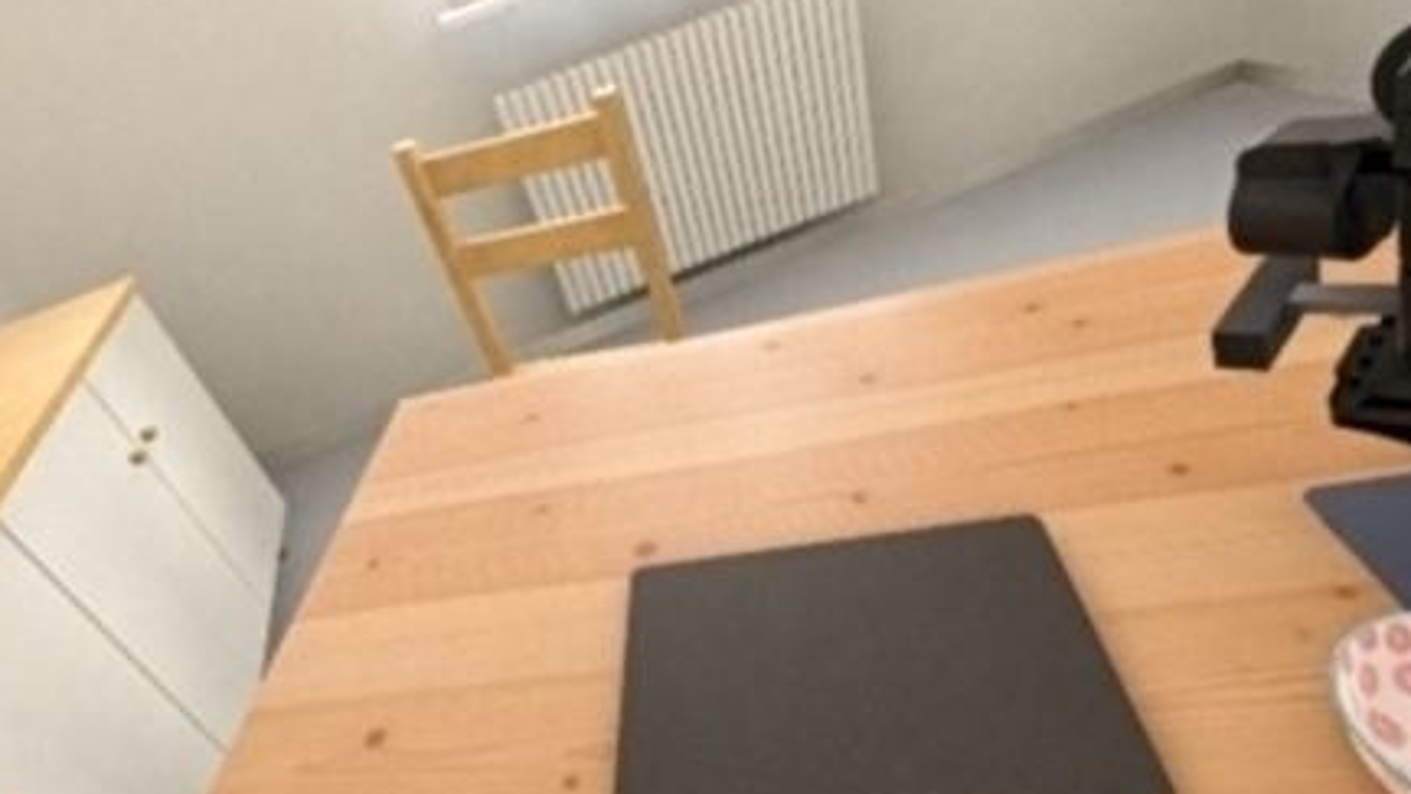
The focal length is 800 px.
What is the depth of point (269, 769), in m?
0.61
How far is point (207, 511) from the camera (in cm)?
165.6
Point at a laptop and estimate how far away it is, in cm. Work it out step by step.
Position in the image: (925, 727)
Edges: (621, 689), (1113, 665)
Size in pixels = sqrt((1113 - 621)**2 + (689 - 665)**2) = 493 px
True size ~ 30.4 cm
Distance = focal length * true size / size in pixels = 800 * 30.4 / 493 = 49.3 cm
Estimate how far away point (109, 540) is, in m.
1.30
